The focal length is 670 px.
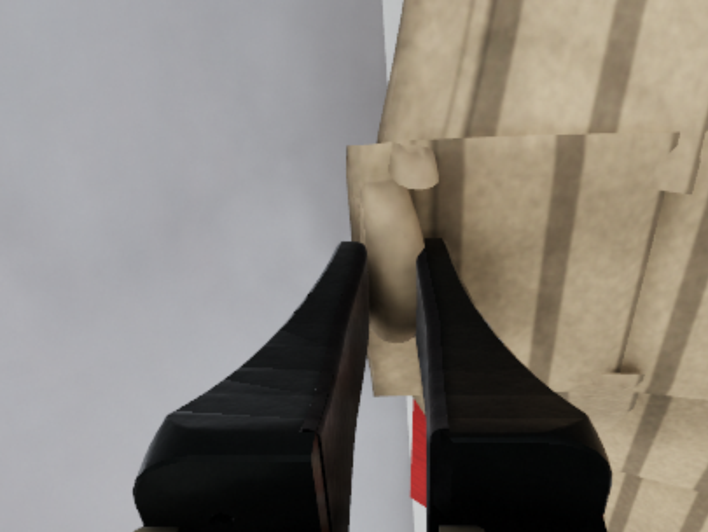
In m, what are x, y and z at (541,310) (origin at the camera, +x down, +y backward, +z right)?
(0.012, -0.175, 0.050)

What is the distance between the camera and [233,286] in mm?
367

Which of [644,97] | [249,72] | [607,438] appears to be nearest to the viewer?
[644,97]

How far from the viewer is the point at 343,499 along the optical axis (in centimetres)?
11.8

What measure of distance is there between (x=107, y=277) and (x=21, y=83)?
9.1cm

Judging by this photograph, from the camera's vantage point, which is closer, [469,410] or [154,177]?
[469,410]

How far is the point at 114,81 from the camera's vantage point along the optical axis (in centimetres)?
27.3

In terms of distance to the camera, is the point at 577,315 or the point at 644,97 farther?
the point at 577,315

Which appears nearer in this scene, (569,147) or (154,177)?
(569,147)

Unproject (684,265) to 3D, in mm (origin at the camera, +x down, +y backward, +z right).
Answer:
(0, -164, 85)

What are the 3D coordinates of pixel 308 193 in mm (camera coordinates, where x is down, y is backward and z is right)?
(-43, -390, -26)

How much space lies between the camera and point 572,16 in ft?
0.449

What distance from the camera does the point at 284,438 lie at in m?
0.087

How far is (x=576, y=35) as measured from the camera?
0.453 feet

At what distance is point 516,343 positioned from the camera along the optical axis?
18.3 centimetres

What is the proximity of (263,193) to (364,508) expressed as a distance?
1.108ft

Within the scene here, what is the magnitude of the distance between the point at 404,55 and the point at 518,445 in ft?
0.295

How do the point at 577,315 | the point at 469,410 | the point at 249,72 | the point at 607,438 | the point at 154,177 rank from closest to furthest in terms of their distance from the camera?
the point at 469,410 → the point at 577,315 → the point at 607,438 → the point at 154,177 → the point at 249,72

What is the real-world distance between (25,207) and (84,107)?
0.044m

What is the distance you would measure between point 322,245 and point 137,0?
0.617 ft

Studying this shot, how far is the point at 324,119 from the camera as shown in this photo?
37.9cm

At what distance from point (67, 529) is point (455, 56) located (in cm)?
29.9

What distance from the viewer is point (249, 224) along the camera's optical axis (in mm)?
361
